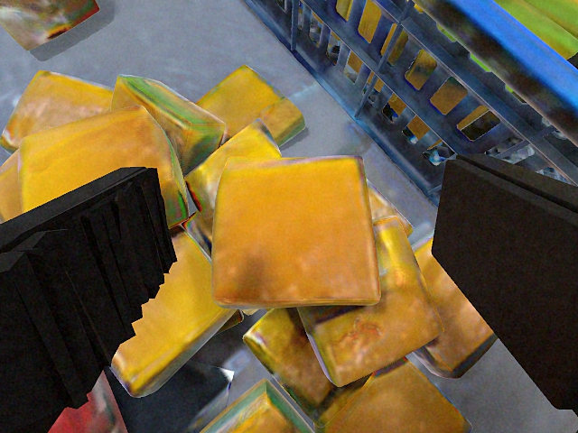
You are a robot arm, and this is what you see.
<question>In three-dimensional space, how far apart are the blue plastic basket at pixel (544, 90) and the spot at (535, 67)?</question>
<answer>1.1 centimeters</answer>
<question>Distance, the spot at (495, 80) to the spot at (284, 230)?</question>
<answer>13.5 centimeters</answer>
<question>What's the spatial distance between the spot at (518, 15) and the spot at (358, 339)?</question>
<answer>24.2 centimeters</answer>
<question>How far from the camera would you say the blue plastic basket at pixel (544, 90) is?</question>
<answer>13.0 centimeters</answer>
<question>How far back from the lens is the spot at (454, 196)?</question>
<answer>7.2 centimeters</answer>
